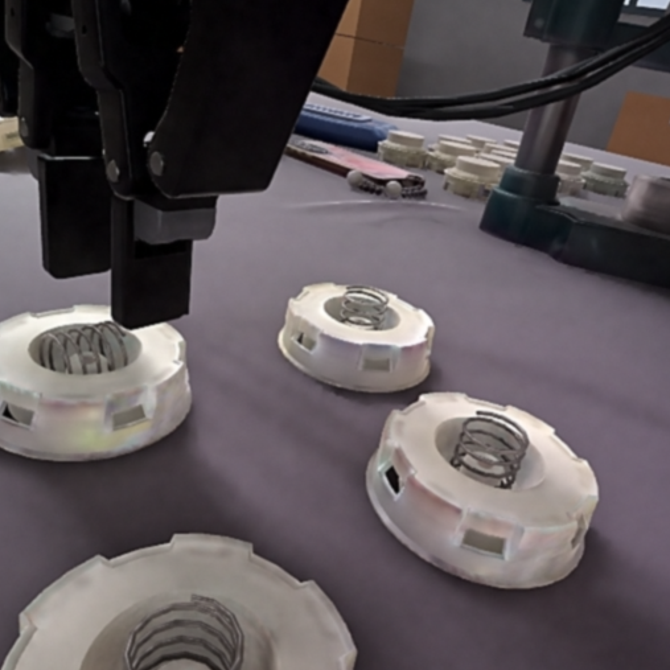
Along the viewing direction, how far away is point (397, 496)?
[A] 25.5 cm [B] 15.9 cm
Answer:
[B] 15.9 cm
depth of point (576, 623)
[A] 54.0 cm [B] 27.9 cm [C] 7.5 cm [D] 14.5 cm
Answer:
[D] 14.5 cm
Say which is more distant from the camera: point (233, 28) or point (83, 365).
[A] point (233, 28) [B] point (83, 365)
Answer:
[B] point (83, 365)
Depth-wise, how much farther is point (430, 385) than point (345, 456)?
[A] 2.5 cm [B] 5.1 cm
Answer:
[B] 5.1 cm
